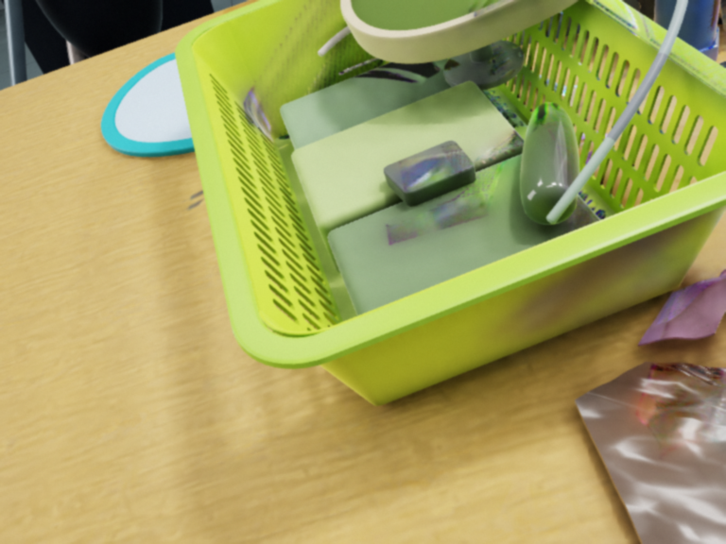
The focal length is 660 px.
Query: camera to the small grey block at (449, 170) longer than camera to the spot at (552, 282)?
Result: Yes.
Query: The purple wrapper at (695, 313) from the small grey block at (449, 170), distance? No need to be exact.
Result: 11 cm.
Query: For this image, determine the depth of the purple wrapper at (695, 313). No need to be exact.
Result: 25 cm.
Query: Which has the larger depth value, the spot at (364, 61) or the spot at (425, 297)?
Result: The spot at (364, 61).
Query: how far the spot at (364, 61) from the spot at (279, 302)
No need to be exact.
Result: 21 cm.
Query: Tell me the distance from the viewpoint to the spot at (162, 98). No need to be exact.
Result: 49 cm.
